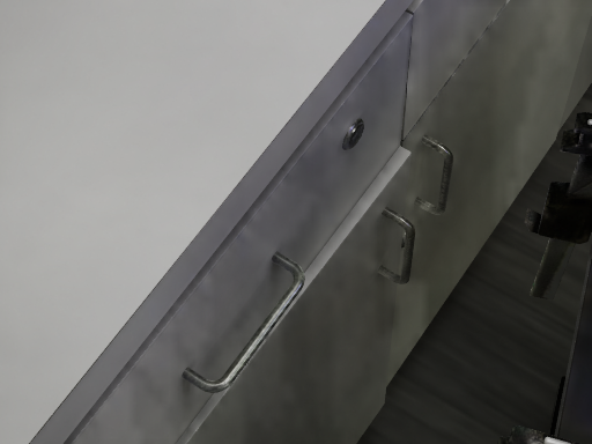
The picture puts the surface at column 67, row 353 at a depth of 25.4 inches.
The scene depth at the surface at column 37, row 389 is 25.0 inches.
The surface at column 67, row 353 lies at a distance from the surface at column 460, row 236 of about 31.1 inches.
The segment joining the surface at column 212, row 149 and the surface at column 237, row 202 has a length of 1.4 inches.
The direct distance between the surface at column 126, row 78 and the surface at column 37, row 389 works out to 8.1 inches.
